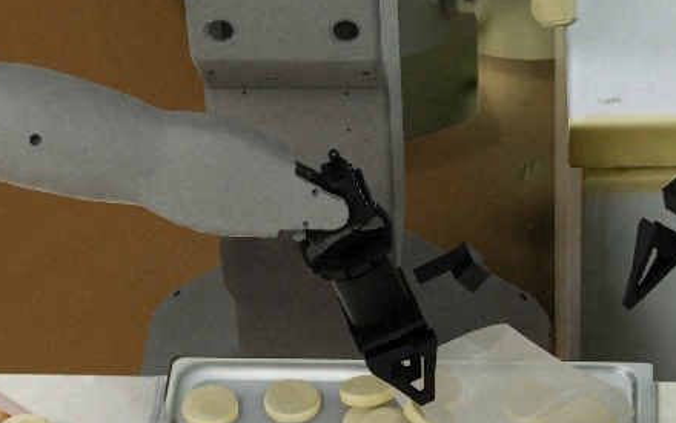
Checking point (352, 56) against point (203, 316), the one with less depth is point (352, 56).
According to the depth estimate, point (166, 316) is 11 ft from the camera.
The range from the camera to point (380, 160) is 9 ft.
